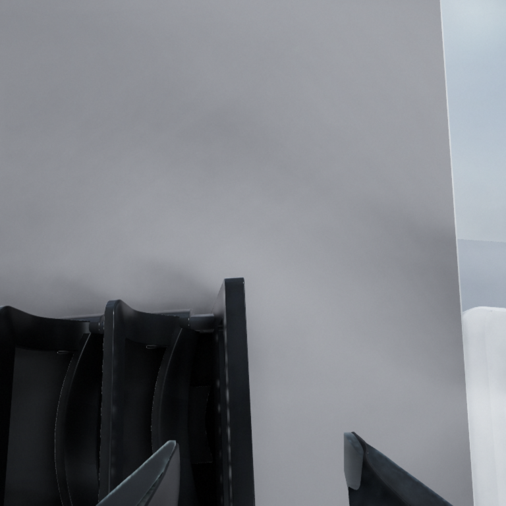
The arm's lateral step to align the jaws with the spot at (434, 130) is 12 centimeters right.
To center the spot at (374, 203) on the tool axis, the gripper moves 8 centimeters right and 5 centimeters up.
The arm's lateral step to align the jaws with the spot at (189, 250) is 4 centimeters left.
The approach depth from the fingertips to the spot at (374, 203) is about 18 centimeters.
